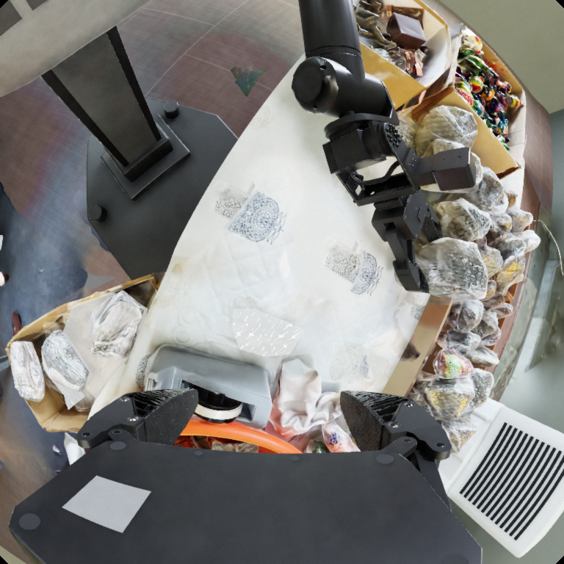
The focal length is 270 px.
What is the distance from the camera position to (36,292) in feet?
3.10

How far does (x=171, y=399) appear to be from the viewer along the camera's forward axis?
12.4cm

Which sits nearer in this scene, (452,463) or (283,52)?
(452,463)

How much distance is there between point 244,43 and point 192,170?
987 mm

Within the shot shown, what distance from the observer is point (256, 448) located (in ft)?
1.45

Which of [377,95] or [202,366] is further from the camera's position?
[202,366]

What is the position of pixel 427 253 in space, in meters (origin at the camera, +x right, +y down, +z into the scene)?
(0.251, -0.049, 0.418)

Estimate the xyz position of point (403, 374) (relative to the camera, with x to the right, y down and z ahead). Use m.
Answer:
(0.244, 0.185, 0.484)

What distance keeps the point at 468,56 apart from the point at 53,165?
1.68m

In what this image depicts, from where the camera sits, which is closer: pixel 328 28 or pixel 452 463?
pixel 328 28

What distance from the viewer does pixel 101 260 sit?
102.1 centimetres

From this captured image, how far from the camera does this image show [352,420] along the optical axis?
0.14 meters

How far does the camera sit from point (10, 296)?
0.91 meters

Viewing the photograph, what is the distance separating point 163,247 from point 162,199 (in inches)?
6.21

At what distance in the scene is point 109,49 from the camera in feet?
0.87

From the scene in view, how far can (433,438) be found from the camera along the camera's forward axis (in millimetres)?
77

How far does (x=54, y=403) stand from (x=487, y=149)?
49.06 inches
